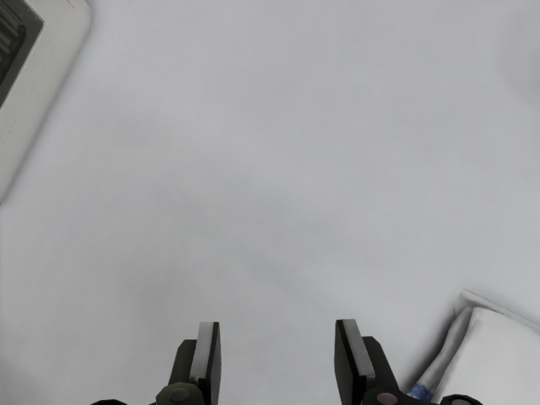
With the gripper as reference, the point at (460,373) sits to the right.
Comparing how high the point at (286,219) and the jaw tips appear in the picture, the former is higher.
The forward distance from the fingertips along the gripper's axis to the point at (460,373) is 10.0 centimetres.
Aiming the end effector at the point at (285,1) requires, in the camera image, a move up.
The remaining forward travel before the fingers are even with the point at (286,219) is 16.7 centimetres.
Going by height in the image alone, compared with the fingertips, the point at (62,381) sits lower.
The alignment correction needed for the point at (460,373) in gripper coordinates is 10.8 centimetres right and 8.2 centimetres down.
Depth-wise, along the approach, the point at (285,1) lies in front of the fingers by 23.8 centimetres.
